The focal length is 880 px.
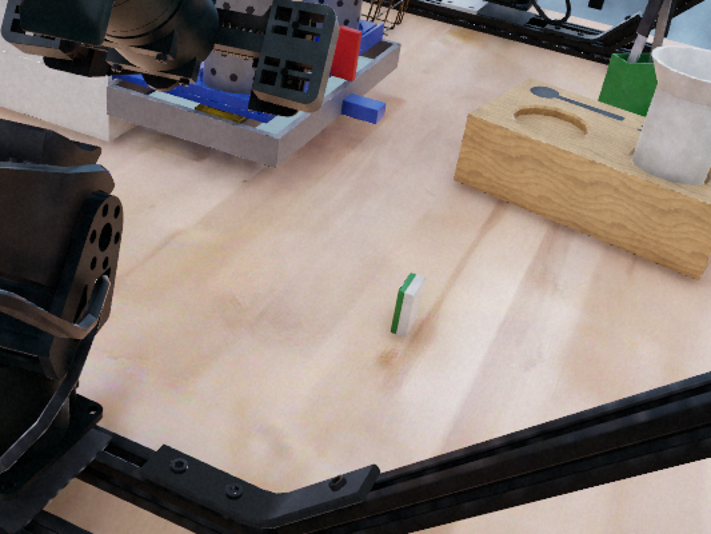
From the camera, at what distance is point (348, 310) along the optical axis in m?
0.582

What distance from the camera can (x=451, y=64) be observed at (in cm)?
101.2

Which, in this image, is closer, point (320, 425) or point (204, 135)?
point (320, 425)

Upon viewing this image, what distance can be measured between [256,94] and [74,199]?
0.165m

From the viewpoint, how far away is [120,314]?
0.545 metres

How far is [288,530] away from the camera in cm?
38.6

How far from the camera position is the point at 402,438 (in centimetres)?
48.7

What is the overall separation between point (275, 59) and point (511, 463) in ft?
0.844

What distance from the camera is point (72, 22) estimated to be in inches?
13.97

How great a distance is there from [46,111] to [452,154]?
1.182 feet

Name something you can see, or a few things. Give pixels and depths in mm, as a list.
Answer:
- wooden block (586,152): 691 mm
- small rectangular block (404,322): 557 mm

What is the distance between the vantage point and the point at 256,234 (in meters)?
0.646

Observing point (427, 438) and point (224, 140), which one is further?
point (224, 140)

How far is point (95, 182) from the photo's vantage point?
13.83 inches

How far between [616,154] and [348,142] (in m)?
0.239

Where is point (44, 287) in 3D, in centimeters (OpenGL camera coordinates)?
(-11.8, -0.8, -33.1)

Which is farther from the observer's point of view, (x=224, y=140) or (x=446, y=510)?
(x=224, y=140)

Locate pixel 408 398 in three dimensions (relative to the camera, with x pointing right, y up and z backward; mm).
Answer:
(31, -77, -516)
